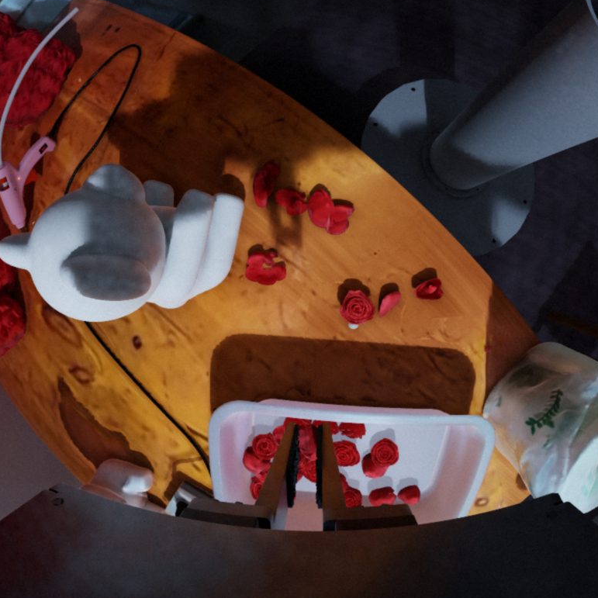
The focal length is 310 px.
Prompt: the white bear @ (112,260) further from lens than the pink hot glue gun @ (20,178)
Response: nope

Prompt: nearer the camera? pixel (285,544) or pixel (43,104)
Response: pixel (285,544)

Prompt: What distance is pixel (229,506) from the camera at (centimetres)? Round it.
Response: 8 cm

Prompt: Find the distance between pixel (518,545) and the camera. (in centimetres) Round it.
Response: 4 cm

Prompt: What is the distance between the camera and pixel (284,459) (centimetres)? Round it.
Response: 12 cm

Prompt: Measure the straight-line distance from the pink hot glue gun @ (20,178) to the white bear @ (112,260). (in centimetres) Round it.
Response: 35 cm

